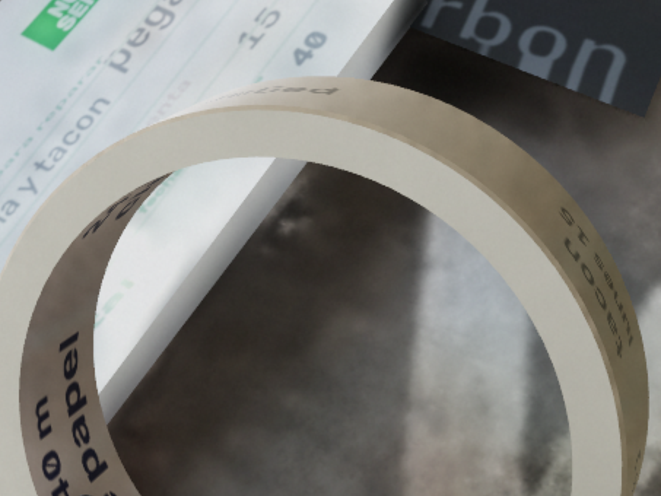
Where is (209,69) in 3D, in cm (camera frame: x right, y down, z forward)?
(-3.0, -4.5, 40.5)

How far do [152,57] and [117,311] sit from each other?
0.072 meters

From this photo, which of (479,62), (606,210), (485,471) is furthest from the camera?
(479,62)

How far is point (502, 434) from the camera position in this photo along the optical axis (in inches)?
14.33

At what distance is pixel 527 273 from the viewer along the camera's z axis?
0.210 m

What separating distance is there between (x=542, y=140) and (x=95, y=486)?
7.23 inches

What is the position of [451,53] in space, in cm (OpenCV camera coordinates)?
(3.1, -5.0, 42.0)

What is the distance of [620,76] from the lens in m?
0.411

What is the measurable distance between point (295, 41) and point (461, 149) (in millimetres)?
195

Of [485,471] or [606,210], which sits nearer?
[485,471]

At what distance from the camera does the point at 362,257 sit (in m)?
0.390

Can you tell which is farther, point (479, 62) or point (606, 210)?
point (479, 62)

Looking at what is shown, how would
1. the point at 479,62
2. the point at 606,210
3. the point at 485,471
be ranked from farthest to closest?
the point at 479,62 → the point at 606,210 → the point at 485,471

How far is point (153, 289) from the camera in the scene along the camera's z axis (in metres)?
0.376

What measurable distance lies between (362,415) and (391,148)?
165 mm

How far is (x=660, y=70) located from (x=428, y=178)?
215 millimetres

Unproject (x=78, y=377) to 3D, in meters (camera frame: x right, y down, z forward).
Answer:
(-0.041, 0.021, 0.258)

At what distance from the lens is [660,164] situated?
39.8 centimetres

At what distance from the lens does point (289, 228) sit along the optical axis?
0.396m

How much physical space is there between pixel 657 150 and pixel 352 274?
81 mm

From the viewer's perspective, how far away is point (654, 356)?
1.218ft

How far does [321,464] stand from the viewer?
0.363m
